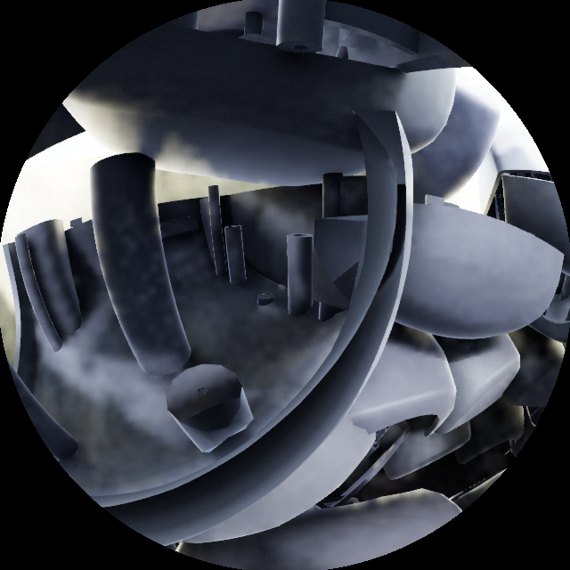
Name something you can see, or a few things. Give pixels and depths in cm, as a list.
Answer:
- housing (470, 269): 4.3 cm

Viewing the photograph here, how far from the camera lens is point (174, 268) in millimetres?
88

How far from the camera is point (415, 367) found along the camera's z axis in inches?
2.70

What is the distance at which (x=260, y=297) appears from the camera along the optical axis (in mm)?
77

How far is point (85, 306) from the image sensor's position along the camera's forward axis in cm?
5.4

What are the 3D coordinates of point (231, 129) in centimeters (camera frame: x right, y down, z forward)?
(-0.8, -2.2, 2.1)

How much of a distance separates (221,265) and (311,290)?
0.163ft

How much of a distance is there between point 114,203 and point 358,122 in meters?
0.04

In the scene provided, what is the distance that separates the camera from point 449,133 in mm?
48

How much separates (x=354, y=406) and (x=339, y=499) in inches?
3.73

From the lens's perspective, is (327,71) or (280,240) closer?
(327,71)

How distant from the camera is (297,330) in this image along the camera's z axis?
0.187ft

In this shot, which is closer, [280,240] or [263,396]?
[263,396]

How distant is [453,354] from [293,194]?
11.9 cm

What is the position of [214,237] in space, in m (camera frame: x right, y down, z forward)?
(-0.033, -0.022, 0.086)

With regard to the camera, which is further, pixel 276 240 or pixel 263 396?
pixel 276 240

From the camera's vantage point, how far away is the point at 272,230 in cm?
8.5

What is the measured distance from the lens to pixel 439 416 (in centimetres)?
6.2
